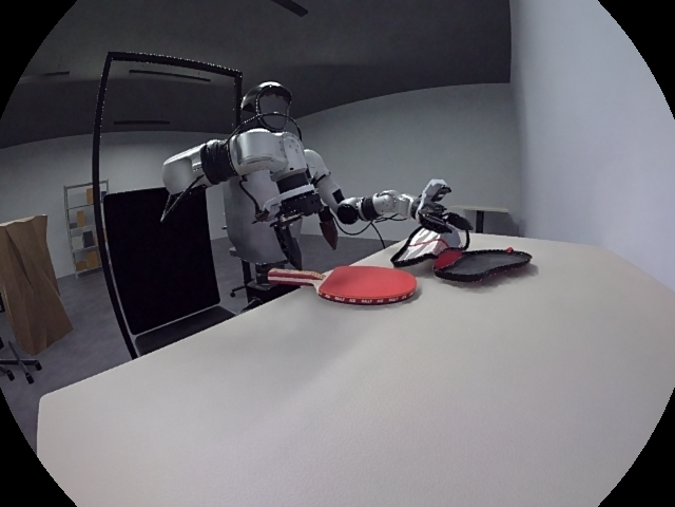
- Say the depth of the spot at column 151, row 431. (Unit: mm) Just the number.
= 115
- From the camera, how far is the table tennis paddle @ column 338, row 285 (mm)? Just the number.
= 374
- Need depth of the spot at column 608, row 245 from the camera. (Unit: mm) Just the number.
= 542
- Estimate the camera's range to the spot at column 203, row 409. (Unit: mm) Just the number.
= 150
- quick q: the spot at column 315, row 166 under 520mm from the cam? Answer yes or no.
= no
